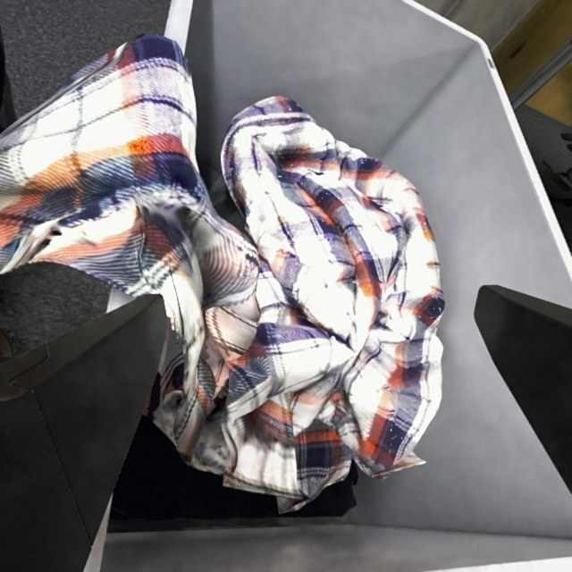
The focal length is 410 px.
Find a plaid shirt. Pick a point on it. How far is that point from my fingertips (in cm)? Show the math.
Where the fingertips would meet: at (321, 307), depth ~ 11.2 cm
Plaid shirt: at (275, 341), depth ~ 32.9 cm
Ahead = object depth - fingertip depth = 32.9 - 11.2 = 21.7 cm
Right of the fingertips ~ -1.8 cm
Down from the fingertips ~ 3.9 cm
Total distance = sqrt(ahead**2 + right**2 + down**2) = sqrt(21.7**2 + (-1.8)**2 + 3.9**2) = 22.1 cm
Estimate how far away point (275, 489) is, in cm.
30.9
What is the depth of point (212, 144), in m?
0.69
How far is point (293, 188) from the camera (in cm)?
48.9
